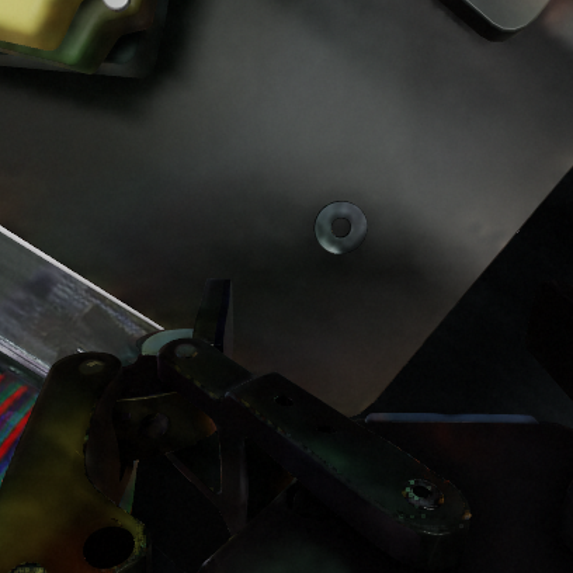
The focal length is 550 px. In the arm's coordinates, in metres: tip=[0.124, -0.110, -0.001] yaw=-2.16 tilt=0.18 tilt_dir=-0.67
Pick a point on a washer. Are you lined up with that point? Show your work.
Washer: pixel (357, 238)
Spot straight below the gripper: (351, 268)
Error right in the picture ≈ 0.001 m
Error up in the picture ≈ 0.013 m
Picture right, in the arm's axes = (cos(yaw), sin(yaw)) = (cos(-2.16), sin(-2.16)) = (-0.556, -0.831)
Picture up, in the arm's axes = (-sin(yaw), cos(yaw)) = (0.831, -0.556)
Move = error right * picture right + error up * picture up = 0.001 * (-0.556, -0.831) + 0.013 * (0.831, -0.556) = (0.010, -0.008) m
New position = tip + move = (0.124, -0.110) + (0.010, -0.008) = (0.134, -0.118) m
Length of the move = sqrt(0.010^2 + (-0.008)^2) = 0.013 m
Lined up (within 0.02 m)? 0.013 < 0.02, so yes
